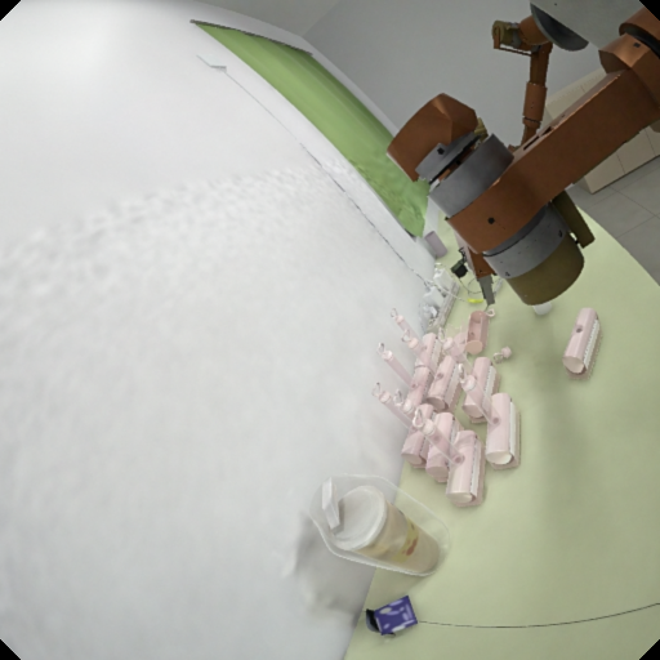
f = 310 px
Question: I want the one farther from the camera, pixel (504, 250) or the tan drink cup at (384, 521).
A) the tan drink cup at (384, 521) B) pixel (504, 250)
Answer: A

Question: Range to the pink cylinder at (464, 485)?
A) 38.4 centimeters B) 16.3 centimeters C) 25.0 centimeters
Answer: A

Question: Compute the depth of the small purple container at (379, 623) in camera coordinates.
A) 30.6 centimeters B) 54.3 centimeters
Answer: A

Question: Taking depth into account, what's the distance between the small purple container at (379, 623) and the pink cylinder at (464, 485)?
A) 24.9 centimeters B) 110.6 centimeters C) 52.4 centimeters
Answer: A

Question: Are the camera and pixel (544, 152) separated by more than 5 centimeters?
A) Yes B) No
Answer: A

